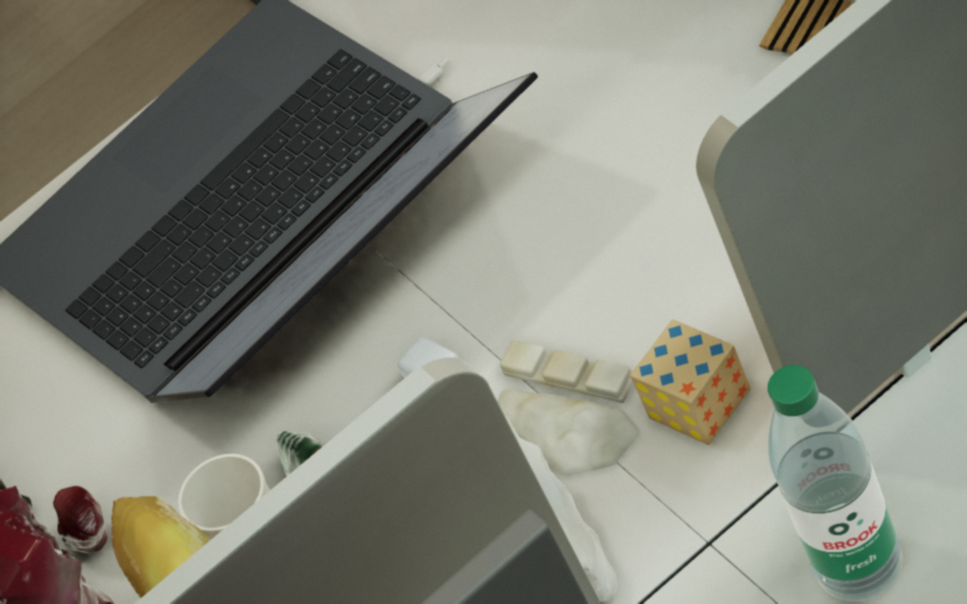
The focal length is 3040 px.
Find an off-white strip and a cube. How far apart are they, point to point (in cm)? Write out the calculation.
Off-white strip: pixel (605, 387), depth ≈ 225.2 cm
Cube: pixel (677, 367), depth ≈ 219.0 cm
Offset in the image plane ≈ 5.2 cm
Depth offset = 225.2 − 219.0 = 6.2 cm
Total distance = √(offset in the image plane² + depth offset²) = √(5.2² + 6.2²) = 8.1 cm
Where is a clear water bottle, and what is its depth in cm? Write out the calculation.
Position in the image: (848, 546)
Edges: (784, 499), (872, 465)
Apparent span = √((872 − 784)² + (499 − 465)²) = 94 px
Actual span ≈ 6.2 cm
Depth = focal length × actual span / apparent span = 3040 × 6.2 / 94 = 200.5 cm
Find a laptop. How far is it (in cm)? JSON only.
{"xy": [172, 208], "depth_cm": 249.5}
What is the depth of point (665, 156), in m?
2.389
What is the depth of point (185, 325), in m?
2.414
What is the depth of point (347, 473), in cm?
186.8
